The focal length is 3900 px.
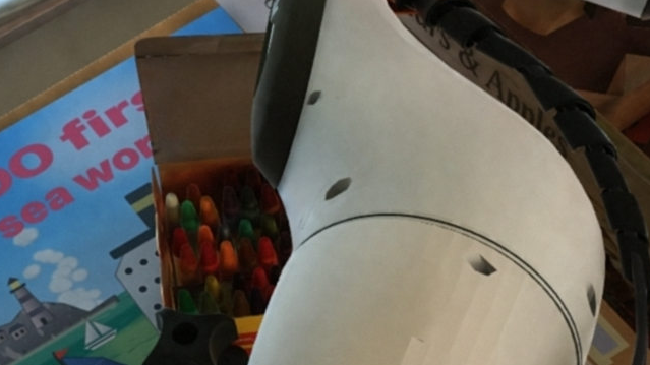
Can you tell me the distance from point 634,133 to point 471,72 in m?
0.11

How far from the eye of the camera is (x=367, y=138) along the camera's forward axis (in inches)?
53.93

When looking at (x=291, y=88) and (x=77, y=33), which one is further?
(x=77, y=33)

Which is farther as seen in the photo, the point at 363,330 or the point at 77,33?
the point at 77,33

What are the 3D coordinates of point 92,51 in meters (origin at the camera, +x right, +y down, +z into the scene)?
(-0.114, -0.064, 1.902)

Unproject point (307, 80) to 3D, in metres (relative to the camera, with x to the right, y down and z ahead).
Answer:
(-0.006, -0.036, 1.397)

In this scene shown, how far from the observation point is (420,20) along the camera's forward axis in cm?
177.3

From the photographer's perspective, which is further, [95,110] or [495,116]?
[95,110]

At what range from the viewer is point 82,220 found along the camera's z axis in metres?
1.77

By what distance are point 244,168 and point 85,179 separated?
164 millimetres

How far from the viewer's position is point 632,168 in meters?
1.68

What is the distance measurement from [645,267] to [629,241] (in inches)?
0.48

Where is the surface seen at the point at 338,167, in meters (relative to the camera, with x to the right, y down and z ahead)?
(0.005, -0.005, 1.371)

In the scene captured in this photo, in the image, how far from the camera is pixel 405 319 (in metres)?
1.30

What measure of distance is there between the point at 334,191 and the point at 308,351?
0.283 ft

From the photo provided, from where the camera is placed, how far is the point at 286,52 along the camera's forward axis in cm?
140.8

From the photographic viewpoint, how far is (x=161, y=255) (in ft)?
5.32

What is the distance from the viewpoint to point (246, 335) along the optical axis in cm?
163.6

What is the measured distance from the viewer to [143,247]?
1.75 metres

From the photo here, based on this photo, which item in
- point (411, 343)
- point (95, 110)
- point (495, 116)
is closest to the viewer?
point (411, 343)

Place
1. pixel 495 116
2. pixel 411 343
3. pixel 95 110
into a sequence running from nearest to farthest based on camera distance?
pixel 411 343 < pixel 495 116 < pixel 95 110

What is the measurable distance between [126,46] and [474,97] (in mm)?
472

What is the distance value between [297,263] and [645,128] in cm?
51.8
